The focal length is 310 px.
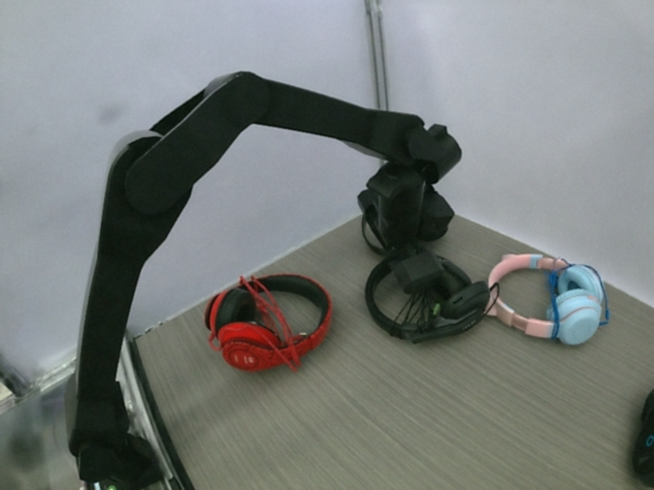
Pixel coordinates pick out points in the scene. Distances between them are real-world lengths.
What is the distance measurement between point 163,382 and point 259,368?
16.7 centimetres

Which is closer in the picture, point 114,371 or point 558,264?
point 114,371

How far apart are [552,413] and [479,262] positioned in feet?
1.04

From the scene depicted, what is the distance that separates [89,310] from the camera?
17.7 centimetres

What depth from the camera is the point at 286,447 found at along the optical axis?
316 mm

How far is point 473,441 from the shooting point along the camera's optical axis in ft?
0.93

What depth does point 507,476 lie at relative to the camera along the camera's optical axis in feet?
0.78

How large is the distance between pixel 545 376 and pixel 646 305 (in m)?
0.31

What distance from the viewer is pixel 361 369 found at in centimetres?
39.8

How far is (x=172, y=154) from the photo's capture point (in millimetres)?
161

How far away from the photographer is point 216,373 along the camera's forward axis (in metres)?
0.41

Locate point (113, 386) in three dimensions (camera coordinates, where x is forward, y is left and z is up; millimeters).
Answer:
(208, 186, -124)

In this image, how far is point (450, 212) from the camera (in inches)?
16.74

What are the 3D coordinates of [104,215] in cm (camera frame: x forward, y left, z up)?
(15.3, 13.3, 1.8)

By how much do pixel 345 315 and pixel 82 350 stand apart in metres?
0.38

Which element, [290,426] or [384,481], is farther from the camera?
[290,426]

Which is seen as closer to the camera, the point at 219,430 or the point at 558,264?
the point at 219,430
